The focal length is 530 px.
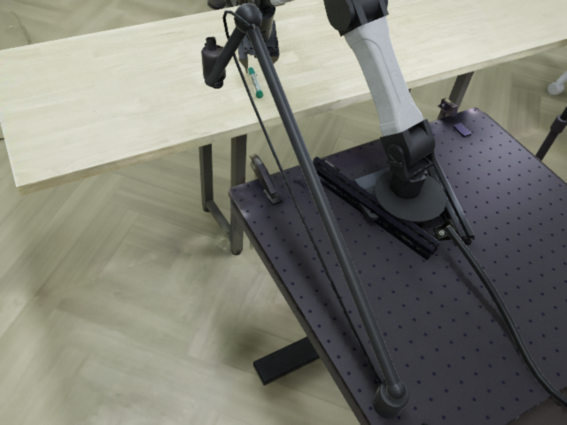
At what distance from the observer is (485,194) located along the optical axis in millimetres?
1084

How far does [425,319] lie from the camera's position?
2.902 feet

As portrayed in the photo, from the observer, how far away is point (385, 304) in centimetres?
89.8

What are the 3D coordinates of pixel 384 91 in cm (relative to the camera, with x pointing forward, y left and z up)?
(92.6, -17.8, 21.2)

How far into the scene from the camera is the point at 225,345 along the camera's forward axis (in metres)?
1.652

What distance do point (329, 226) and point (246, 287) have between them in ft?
3.562

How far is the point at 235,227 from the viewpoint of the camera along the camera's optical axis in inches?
68.51

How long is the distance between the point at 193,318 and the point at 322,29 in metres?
0.983

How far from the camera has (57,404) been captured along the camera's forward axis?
1.501m

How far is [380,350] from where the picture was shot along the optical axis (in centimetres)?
73.4

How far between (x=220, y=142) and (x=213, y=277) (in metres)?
0.668

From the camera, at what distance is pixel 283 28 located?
1561 millimetres

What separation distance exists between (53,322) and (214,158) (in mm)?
879

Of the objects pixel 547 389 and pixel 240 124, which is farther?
pixel 240 124

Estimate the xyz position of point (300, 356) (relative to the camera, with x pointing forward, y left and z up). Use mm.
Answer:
(1572, -51, -428)

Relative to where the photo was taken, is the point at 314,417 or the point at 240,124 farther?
the point at 314,417

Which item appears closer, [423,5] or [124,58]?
[124,58]

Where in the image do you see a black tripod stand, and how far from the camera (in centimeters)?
(562, 120), 138.5 centimeters
